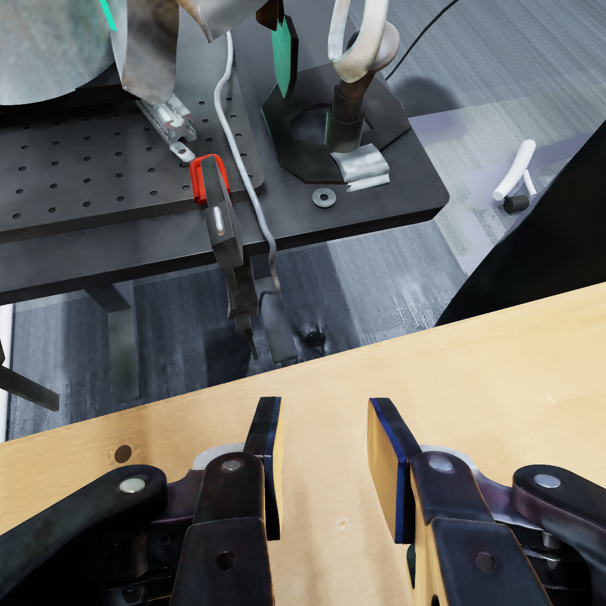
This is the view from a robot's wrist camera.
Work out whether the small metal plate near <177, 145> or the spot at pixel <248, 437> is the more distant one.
The small metal plate near <177, 145>.
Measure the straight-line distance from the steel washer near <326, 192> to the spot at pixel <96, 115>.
22.1 cm.
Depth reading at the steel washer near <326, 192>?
32.0 cm.
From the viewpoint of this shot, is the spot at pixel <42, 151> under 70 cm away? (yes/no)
Yes.
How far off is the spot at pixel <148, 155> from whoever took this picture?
32.3 cm.
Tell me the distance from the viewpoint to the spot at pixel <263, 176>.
31.4 cm.
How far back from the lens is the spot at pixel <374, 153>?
33.5 cm.
